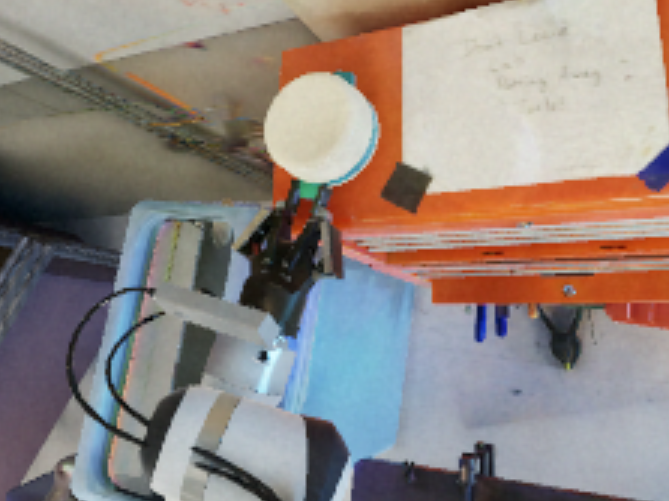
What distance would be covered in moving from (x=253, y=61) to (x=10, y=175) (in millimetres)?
1099

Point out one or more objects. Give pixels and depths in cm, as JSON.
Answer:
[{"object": "white rectangular sheet", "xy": [535, 52], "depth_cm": 63.5}, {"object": "round tub", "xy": [346, 127], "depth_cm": 63.4}]

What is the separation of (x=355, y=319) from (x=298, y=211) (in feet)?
1.95

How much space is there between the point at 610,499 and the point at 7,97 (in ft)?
4.08

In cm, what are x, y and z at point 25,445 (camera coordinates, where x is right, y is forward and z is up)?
(-100.9, 212.3, -62.7)

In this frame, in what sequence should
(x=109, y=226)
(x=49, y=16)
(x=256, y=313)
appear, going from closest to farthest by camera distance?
(x=256, y=313) → (x=49, y=16) → (x=109, y=226)

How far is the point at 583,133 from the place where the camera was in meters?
0.60

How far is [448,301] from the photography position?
48.35 inches

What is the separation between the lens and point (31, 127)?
136.8 centimetres

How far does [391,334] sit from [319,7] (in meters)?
0.91

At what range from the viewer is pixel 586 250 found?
883 millimetres

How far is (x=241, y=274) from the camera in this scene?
918 mm

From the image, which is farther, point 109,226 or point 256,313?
point 109,226

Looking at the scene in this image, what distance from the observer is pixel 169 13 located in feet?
2.82

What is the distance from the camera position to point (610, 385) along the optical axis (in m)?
1.44

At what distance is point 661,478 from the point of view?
1.37 metres

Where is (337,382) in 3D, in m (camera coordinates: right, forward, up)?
(0.012, 1.238, -0.256)
